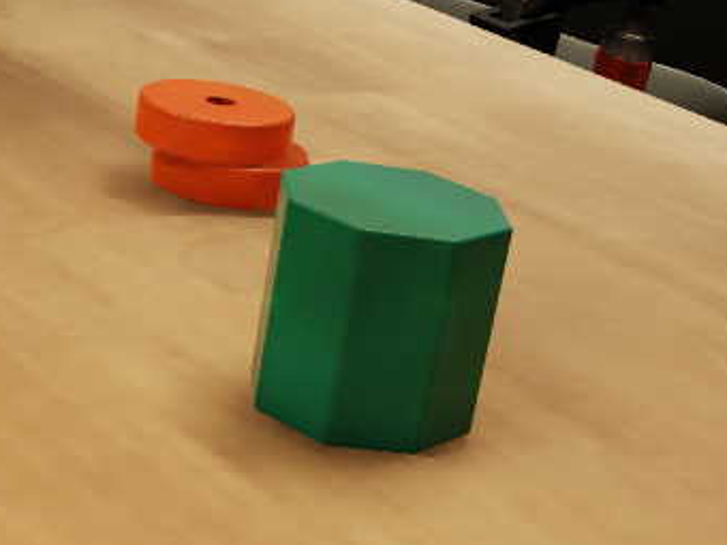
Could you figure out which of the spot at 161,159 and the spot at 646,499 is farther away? spot at 161,159
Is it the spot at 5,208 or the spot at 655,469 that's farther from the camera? spot at 5,208
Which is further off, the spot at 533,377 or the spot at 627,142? spot at 627,142
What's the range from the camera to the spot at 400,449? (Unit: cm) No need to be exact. 27
